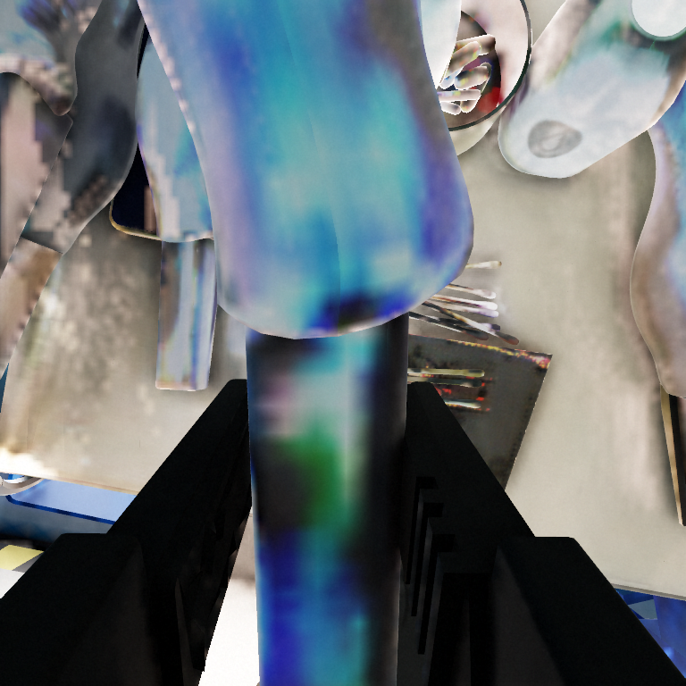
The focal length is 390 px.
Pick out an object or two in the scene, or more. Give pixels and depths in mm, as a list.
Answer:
- swab (506, 338): 210 mm
- model leg (312, 106): 33 mm

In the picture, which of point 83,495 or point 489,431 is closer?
point 489,431

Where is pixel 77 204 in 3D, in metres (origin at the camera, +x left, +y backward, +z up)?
(0.119, -0.174, 0.062)

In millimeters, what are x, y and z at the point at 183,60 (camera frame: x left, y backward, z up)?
(15, -36, 26)

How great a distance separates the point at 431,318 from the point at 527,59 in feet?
0.42

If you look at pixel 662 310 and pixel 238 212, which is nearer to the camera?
pixel 238 212

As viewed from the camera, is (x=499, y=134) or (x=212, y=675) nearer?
(x=499, y=134)

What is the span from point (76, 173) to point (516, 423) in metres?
0.24

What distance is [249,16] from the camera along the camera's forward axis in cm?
3.1

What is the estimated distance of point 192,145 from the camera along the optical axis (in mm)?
167

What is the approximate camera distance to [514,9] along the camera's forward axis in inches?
7.25

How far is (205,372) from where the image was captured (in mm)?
198

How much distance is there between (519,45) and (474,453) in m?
0.22

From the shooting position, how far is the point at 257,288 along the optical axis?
41 millimetres

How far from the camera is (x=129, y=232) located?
20.4 cm

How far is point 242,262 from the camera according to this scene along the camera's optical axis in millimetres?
41

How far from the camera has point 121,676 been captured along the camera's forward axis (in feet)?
0.09

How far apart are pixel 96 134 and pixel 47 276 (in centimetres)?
6.6
